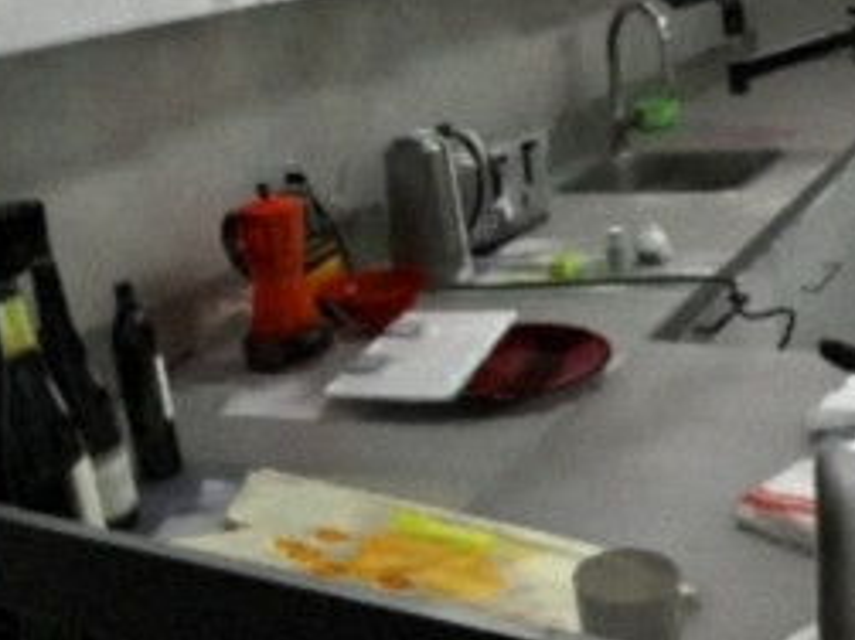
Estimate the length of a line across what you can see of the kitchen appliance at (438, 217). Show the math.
Real span ≈ 25.7 cm
Opposite edges: (432, 126), (444, 288)
Span in the image = sqrt((444 - 432)^2 + (288 - 126)^2) = 162 px
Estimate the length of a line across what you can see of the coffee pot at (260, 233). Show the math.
Real span ≈ 24.1 cm
Opposite edges: (254, 201), (296, 373)
Span in the image = sqrt((296 - 254)^2 + (373 - 201)^2) = 177 px
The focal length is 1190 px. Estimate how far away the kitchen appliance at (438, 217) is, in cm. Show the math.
Distance = focal length * real span / span in the image = 1190 * 25.7 / 162 = 188.8 cm
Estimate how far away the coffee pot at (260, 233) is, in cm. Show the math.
Distance = focal length * real span / span in the image = 1190 * 24.1 / 177 = 162.0 cm
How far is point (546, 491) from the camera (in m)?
1.19
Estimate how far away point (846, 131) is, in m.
2.67
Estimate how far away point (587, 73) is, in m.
2.84
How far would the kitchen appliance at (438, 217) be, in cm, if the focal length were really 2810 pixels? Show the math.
Distance = focal length * real span / span in the image = 2810 * 25.7 / 162 = 445.8 cm
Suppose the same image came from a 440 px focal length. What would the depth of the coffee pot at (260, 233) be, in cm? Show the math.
Distance = focal length * real span / span in the image = 440 * 24.1 / 177 = 59.9 cm
